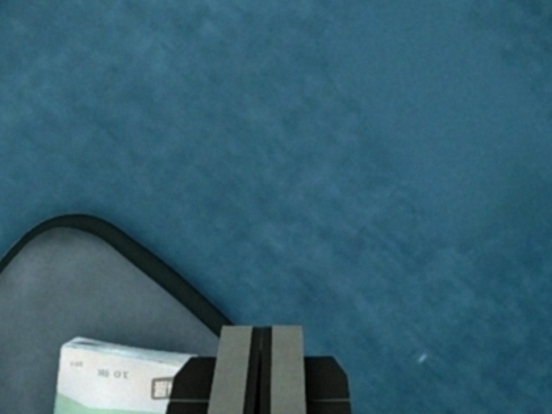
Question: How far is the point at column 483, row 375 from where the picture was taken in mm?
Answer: 312mm.

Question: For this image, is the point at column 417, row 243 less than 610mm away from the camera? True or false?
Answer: True.

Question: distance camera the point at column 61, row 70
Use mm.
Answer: 355mm from the camera.

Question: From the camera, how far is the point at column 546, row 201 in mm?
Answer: It's about 307mm away.

